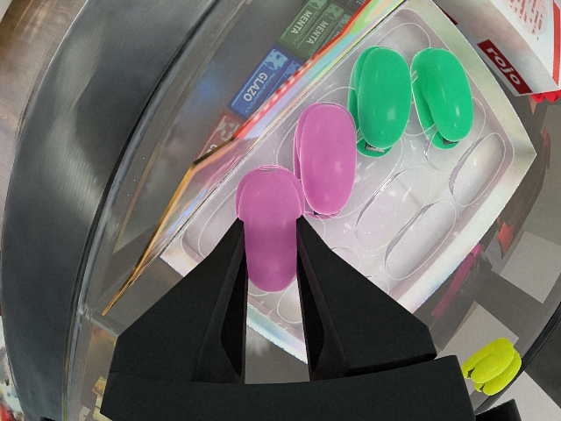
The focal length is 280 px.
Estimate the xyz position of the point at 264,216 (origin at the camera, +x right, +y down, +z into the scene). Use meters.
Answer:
(-0.006, 0.002, 0.105)

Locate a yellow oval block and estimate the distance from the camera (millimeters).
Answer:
(481,368), 176 millimeters

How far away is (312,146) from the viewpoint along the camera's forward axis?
0.391 ft

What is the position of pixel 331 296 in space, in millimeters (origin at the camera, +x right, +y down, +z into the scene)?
(12, 20, 60)

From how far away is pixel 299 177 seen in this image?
0.449 ft

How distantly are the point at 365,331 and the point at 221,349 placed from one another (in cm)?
3.5

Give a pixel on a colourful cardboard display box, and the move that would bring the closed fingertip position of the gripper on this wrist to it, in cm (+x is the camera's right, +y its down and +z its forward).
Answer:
[200,173], offset (-1.2, -1.4, -6.6)

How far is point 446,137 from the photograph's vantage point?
129 mm

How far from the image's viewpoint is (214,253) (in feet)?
0.269

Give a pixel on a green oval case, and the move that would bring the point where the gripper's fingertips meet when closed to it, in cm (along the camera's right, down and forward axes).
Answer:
(451,113), offset (9.2, -5.6, -0.2)

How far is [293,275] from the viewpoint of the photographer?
11.4 cm

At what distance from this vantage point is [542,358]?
0.952ft

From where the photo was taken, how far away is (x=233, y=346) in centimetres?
9.2

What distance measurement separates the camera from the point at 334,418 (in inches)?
1.45

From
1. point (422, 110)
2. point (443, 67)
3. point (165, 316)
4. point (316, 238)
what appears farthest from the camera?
point (422, 110)

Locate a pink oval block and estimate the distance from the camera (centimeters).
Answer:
[260,212], 10.5 centimeters

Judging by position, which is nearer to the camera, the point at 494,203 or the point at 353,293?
the point at 353,293

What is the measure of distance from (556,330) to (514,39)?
0.522 metres

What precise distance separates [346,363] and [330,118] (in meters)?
0.101

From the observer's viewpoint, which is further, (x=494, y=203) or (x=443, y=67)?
(x=494, y=203)

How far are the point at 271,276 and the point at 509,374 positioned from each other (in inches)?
11.05
